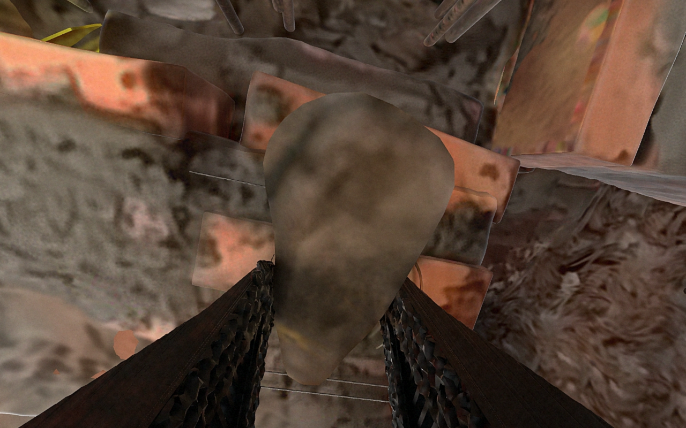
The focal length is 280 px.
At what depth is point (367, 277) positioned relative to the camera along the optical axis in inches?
3.11

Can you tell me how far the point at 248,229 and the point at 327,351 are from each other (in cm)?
7.3

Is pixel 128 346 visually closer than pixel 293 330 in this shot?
No

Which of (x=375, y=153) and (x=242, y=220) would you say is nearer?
(x=375, y=153)

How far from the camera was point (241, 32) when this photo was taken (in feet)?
0.80

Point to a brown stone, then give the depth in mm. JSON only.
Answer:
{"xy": [330, 166], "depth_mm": 79}

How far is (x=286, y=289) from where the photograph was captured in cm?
9.5

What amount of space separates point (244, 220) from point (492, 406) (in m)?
0.13

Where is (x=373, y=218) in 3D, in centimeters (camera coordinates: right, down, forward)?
(0.8, 0.1, 7.5)

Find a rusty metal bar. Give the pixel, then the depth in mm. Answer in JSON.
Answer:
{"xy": [230, 9], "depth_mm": 208}

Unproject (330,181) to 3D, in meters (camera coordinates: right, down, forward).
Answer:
(-0.003, -0.009, 0.079)

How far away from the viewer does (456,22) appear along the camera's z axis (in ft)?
0.65

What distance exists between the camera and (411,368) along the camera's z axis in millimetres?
64

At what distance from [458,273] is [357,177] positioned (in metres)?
0.10

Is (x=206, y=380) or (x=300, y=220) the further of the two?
(x=300, y=220)

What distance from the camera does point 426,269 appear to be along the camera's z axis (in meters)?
0.15

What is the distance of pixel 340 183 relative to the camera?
0.256ft

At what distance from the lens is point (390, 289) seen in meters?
0.08
